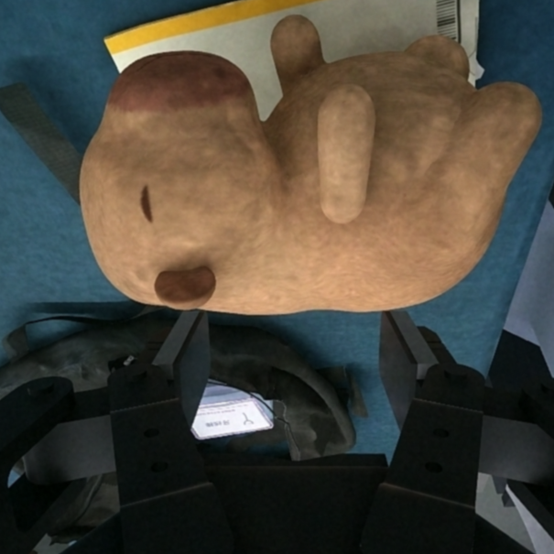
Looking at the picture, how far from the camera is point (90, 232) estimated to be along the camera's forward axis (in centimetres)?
22.4

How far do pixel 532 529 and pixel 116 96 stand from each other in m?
0.779

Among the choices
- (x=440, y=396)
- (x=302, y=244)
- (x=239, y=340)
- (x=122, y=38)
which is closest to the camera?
(x=440, y=396)

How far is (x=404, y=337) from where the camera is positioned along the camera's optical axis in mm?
130

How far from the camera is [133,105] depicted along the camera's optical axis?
0.663ft

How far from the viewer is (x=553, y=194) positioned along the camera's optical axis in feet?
1.734

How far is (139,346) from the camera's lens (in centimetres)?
45.2

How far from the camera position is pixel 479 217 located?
209 millimetres

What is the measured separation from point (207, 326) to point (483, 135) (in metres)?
0.138

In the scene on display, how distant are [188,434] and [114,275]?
0.154 metres

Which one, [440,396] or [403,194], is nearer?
[440,396]

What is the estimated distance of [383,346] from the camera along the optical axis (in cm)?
14.9

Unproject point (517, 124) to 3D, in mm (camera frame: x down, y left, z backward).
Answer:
(-62, -98, -204)

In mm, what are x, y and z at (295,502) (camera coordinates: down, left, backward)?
(34, -3, -75)

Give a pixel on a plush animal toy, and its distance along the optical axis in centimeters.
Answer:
(369, 200), 21.2 centimeters

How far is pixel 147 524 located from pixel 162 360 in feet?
0.201

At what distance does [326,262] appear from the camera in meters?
0.230

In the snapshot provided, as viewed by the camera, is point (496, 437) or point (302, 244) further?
point (302, 244)

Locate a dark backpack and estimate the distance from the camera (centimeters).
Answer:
(298,397), 49.7 centimeters
